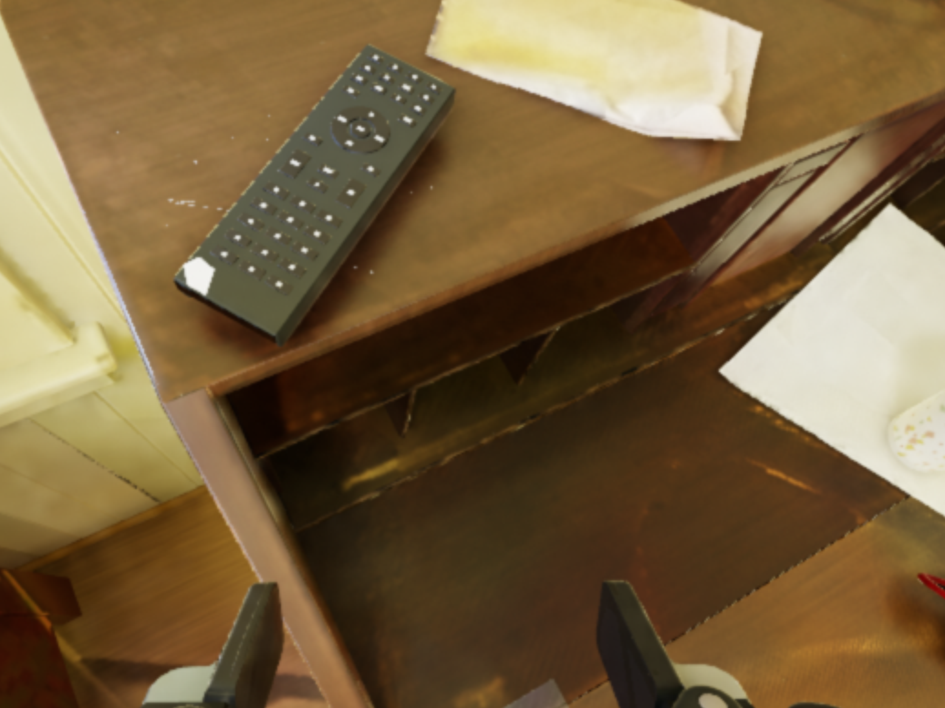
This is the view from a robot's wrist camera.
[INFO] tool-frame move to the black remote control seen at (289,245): 6.1 centimeters to the left; 8.3 centimeters up; 12.3 centimeters forward
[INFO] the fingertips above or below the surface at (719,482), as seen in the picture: below
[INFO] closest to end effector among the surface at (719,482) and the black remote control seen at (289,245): the black remote control seen at (289,245)
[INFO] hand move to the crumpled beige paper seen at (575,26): 8.4 centimeters to the right; 19.2 centimeters up; 25.6 centimeters forward
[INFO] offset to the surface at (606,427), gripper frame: 16.6 centimeters to the right; 9.2 centimeters down; 35.8 centimeters forward
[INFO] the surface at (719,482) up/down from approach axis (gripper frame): 13.6 centimeters down
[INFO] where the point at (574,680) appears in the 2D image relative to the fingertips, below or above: below
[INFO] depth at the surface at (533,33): 33.1 centimeters
